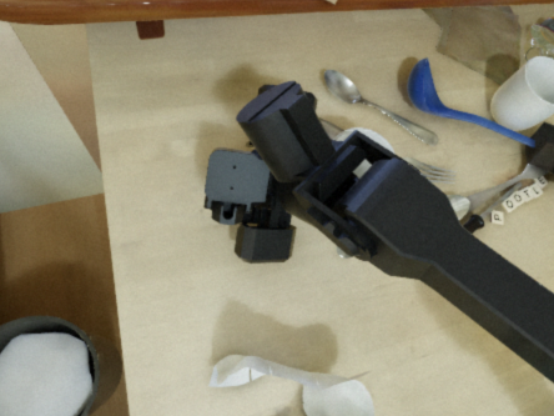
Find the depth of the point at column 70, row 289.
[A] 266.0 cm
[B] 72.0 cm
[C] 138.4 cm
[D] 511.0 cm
[C] 138.4 cm
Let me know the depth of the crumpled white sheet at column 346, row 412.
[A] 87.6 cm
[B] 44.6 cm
[B] 44.6 cm
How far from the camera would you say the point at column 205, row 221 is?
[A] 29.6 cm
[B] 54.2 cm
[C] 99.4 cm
[B] 54.2 cm
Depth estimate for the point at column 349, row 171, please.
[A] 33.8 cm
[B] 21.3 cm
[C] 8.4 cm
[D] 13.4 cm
[A] 33.8 cm
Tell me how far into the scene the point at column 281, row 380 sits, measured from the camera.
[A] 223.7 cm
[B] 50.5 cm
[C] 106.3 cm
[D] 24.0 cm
[B] 50.5 cm
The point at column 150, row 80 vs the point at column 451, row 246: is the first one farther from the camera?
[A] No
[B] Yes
[B] Yes
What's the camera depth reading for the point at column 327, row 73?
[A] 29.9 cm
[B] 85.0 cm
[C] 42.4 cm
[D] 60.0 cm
[D] 60.0 cm
